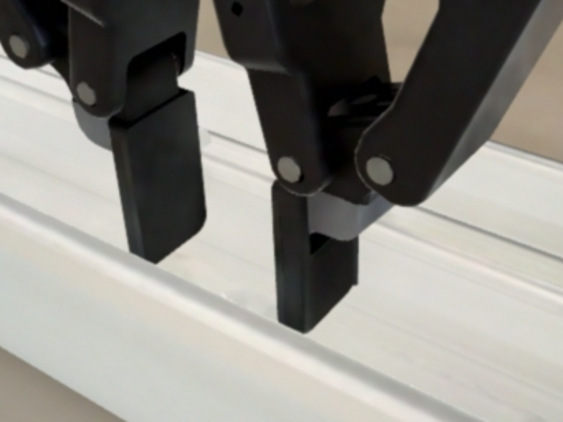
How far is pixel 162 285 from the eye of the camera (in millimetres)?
181

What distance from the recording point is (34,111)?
24.8 cm

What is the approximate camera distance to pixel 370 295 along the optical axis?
0.665 feet

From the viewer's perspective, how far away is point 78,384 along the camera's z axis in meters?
0.22

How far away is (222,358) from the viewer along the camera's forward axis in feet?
0.58

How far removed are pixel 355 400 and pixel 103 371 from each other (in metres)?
0.08

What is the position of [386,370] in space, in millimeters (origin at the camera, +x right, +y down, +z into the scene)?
(23, 35, 191)

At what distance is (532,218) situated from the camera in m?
0.22

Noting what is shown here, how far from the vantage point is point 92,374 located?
214mm

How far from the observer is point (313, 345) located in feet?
0.54

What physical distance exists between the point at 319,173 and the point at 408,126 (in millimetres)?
23

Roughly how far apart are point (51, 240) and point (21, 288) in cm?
2.6

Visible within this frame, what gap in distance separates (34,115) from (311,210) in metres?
0.12

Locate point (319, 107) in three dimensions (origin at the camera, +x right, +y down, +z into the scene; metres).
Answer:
(0.006, -0.017, 0.149)

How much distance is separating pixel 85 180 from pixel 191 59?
0.235 feet

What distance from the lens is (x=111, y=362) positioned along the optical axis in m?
0.20

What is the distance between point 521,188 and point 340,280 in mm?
60

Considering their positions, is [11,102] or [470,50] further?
[11,102]

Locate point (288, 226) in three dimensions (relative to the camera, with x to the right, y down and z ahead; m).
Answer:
(0.001, 0.003, 0.167)
